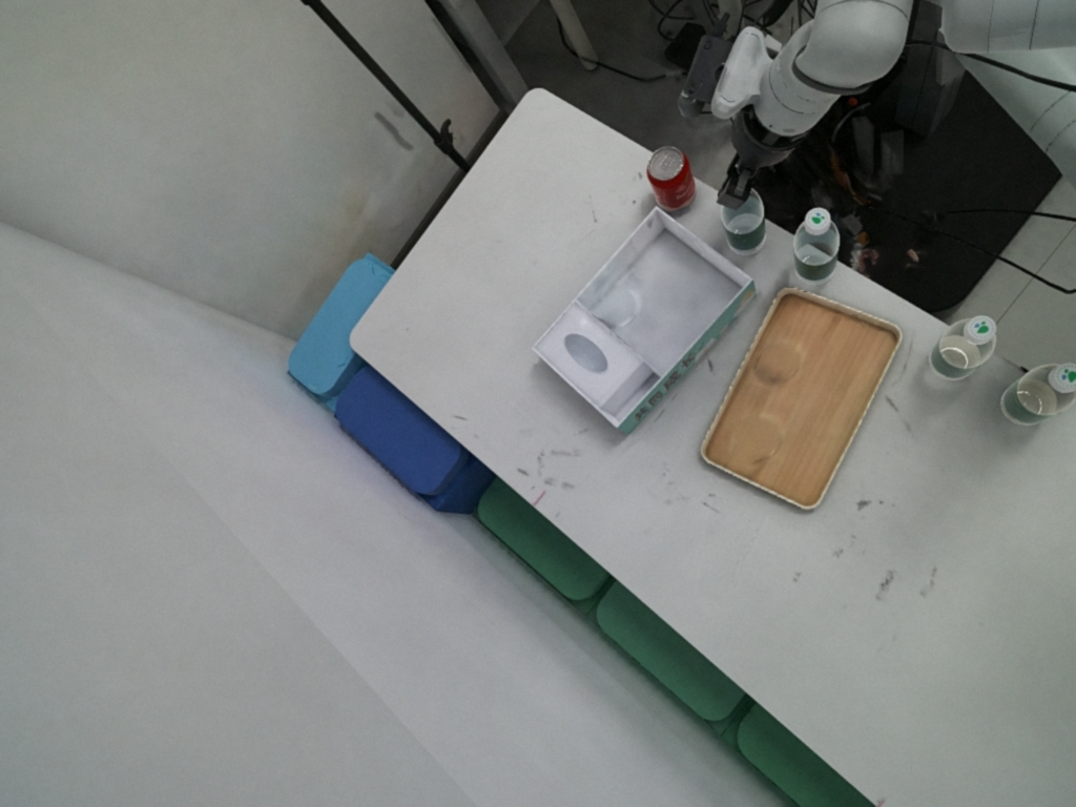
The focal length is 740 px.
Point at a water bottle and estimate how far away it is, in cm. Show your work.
Pixel: (1043, 402)
Edges: (1023, 376), (1049, 417)
Size in the image = √((1049 - 1023)² + (417 - 376)²) = 49 px
Physical size ≈ 6.3 cm
Depth = focal length · physical size / size in the image = 740 · 6.3 / 49 = 95.1 cm
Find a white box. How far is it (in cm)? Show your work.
Pixel: (634, 370)
Edges: (580, 393), (710, 247)
Size in the image = √((710 - 580)² + (393 - 247)²) = 195 px
Physical size ≈ 30.4 cm
Depth = focal length · physical size / size in the image = 740 · 30.4 / 195 = 115.4 cm
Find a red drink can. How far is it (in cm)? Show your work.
Pixel: (668, 163)
Edges: (651, 185), (691, 173)
Size in the image = √((691 - 651)² + (185 - 173)²) = 42 px
Physical size ≈ 6.4 cm
Depth = focal length · physical size / size in the image = 740 · 6.4 / 42 = 112.8 cm
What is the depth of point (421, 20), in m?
1.593
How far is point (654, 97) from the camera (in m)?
1.871
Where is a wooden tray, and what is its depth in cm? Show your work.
Pixel: (812, 426)
Edges: (755, 485), (844, 305)
Size in the image = √((844 - 755)² + (485 - 305)²) = 201 px
Physical size ≈ 30.1 cm
Depth = focal length · physical size / size in the image = 740 · 30.1 / 201 = 110.8 cm
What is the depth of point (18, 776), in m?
0.409
